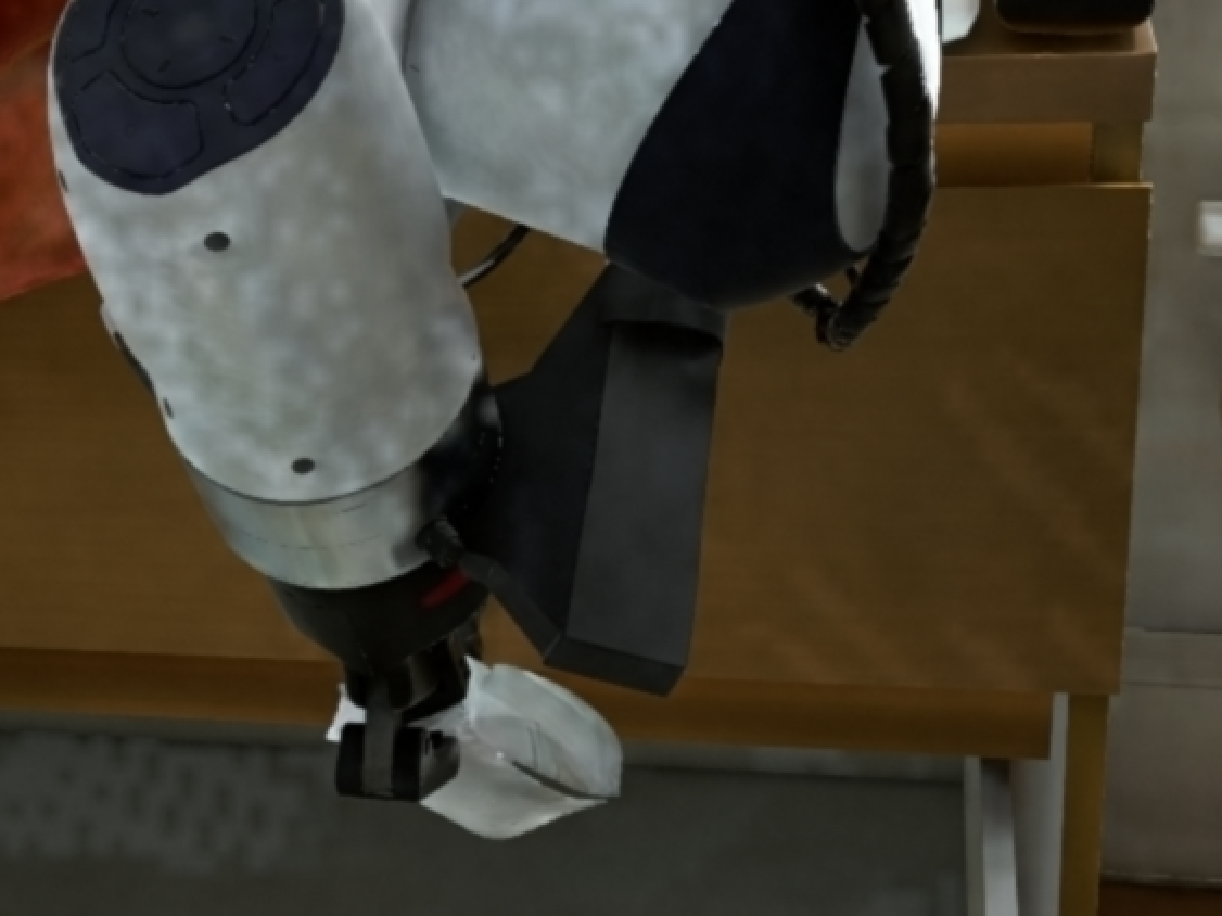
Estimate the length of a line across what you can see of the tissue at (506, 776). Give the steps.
Real size ≈ 6.2 cm
Edges: (478, 833), (553, 683)
Apparent size = √((553 - 478)² + (833 - 683)²) = 168 px
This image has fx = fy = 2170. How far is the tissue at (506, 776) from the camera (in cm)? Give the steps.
Depth = focal length · real size / apparent size = 2170 · 6.2 / 168 = 80.1 cm
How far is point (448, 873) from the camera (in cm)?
106.8
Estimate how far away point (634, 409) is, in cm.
61.4
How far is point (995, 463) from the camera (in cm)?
77.3
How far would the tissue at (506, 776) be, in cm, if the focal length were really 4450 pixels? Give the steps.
Depth = focal length · real size / apparent size = 4450 · 6.2 / 168 = 164.2 cm
